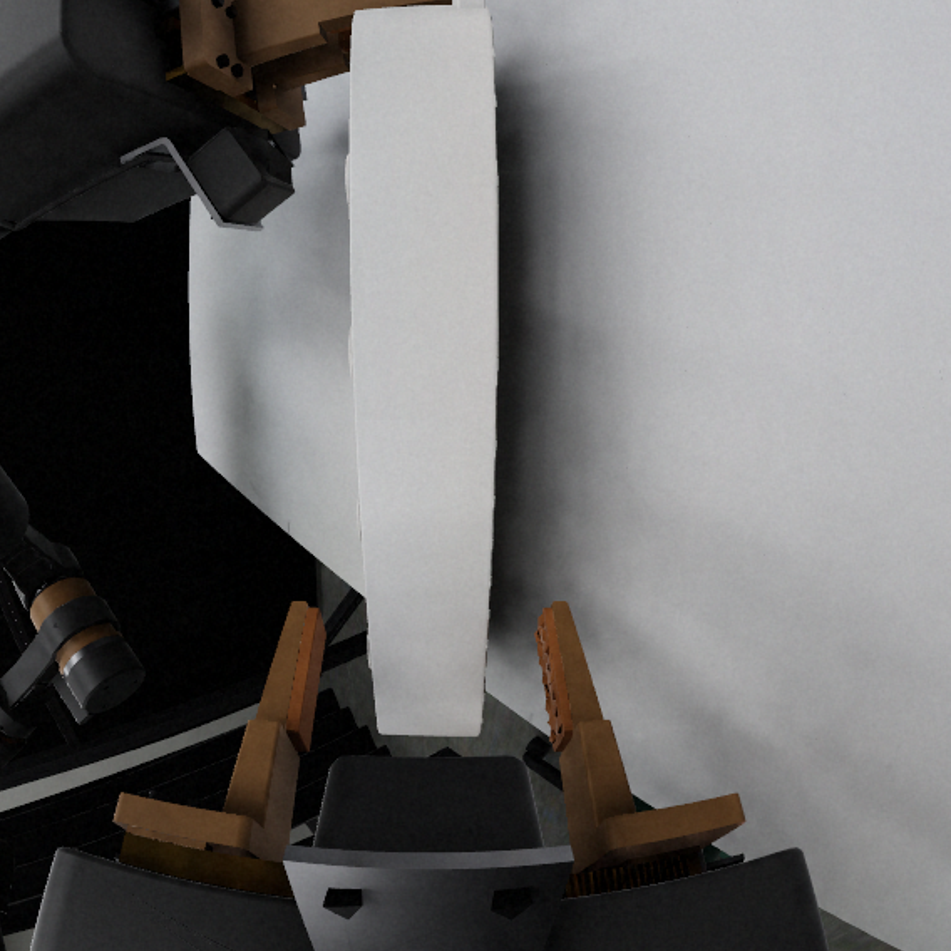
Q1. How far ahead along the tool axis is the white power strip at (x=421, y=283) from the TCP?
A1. 1.0 inches

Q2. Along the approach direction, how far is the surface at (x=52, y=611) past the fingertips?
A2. 4.8 inches

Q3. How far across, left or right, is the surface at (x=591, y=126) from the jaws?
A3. Right by 1.8 inches

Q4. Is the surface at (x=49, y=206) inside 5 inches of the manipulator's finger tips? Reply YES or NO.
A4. NO

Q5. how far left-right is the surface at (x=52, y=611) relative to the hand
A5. Left by 11.9 inches

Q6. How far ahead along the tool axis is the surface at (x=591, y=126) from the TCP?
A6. 2.9 inches

